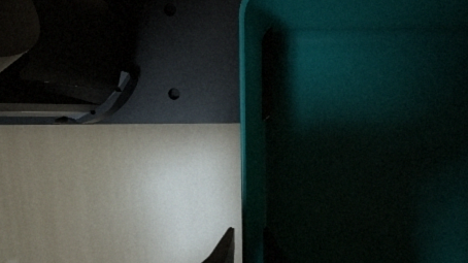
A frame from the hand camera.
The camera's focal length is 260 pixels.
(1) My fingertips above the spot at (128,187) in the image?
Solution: No.
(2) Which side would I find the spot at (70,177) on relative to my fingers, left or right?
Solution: Easy: left.
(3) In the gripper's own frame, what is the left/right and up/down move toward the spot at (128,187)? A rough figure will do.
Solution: Shift 3 inches to the left and 1 inch up.
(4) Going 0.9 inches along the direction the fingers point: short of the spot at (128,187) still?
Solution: Yes
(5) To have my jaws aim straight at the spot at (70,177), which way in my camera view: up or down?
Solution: I'd say up.
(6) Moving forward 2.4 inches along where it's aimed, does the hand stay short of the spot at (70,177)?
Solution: No
